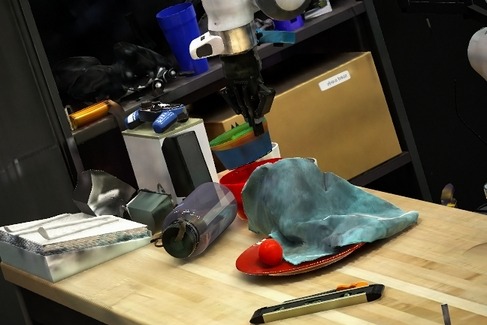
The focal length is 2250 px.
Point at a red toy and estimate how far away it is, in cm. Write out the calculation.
Location: (269, 256)
Edge pixels: (257, 252), (282, 252)
Apparent size = 282 − 257 = 25 px
Real size ≈ 4.3 cm
Depth = focal length × real size ÷ apparent size = 2250 × 4.3 ÷ 25 = 387.0 cm
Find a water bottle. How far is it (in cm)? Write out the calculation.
Location: (208, 211)
Edge pixels: (183, 200), (219, 235)
Apparent size = √((219 − 183)² + (235 − 200)²) = 50 px
Real size ≈ 9.5 cm
Depth = focal length × real size ÷ apparent size = 2250 × 9.5 ÷ 50 = 427.5 cm
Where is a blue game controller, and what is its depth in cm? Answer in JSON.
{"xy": [162, 119], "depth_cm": 452.4}
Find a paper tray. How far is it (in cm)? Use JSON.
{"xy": [36, 262], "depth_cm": 432.7}
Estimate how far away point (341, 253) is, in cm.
386.5
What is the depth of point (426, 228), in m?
3.923
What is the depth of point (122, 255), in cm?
433.1
